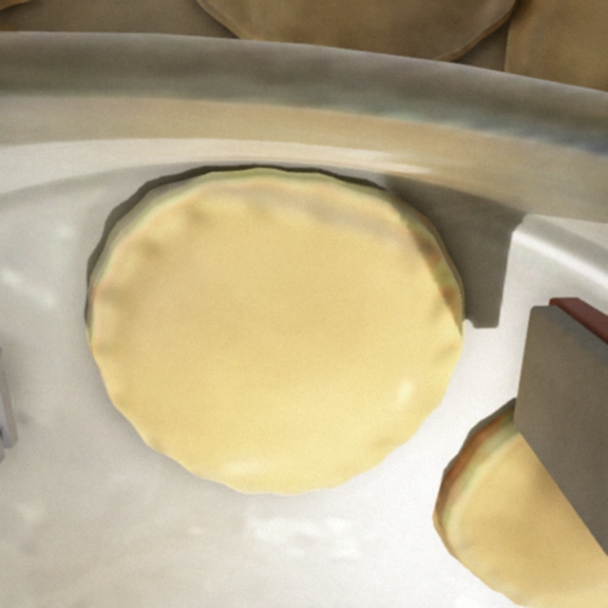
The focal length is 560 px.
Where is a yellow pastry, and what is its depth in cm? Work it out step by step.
Pixel: (332, 305)
Edges: (86, 319), (464, 344)
Size in the image = sqrt((464 - 86)**2 + (344 - 319)**2) = 379 px
Actual size ~ 5.5 cm
Distance from the camera = focal length * actual size / size in the image = 560 * 5.5 / 379 = 8.1 cm
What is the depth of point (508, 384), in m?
0.092
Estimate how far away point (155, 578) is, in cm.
10.3
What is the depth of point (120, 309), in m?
0.079
